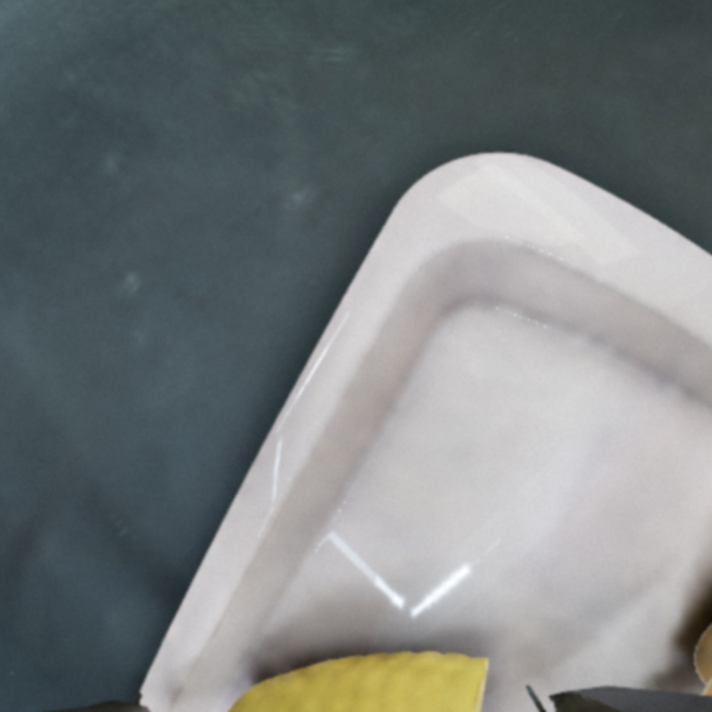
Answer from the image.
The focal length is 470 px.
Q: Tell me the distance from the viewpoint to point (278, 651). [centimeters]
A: about 6.6 centimetres
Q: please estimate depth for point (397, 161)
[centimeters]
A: about 6.9 centimetres
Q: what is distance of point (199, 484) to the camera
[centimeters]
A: about 7.0 centimetres
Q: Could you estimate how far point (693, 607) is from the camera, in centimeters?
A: about 6.2 centimetres
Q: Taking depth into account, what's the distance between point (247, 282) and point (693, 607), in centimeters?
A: about 9.7 centimetres
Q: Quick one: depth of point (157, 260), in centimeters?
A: about 7.2 centimetres
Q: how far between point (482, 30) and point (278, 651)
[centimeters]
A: about 11.3 centimetres
